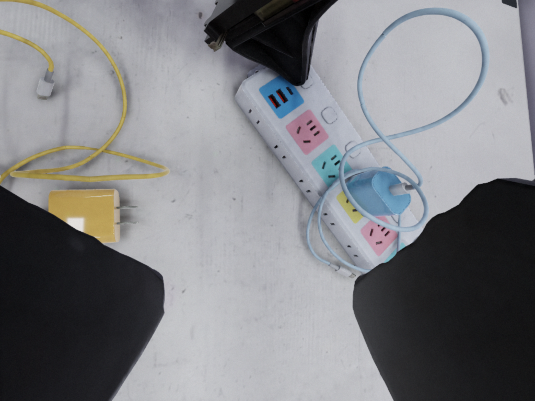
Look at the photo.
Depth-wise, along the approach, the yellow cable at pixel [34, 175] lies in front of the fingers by 0.07 meters.
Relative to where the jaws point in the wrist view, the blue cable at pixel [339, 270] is 0.11 meters down.
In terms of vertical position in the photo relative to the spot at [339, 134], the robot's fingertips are further down.
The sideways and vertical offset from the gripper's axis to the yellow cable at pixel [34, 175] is 0.12 meters left and 0.02 meters up.
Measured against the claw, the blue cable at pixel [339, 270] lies right.
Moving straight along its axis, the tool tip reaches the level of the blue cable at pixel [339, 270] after 0.18 meters.
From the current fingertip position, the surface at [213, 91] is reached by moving 0.05 meters left, 0.07 meters up and 0.22 meters forward.
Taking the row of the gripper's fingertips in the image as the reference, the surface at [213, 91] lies above it.
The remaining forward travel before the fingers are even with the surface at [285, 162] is 0.20 meters.
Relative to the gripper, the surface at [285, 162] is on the right.
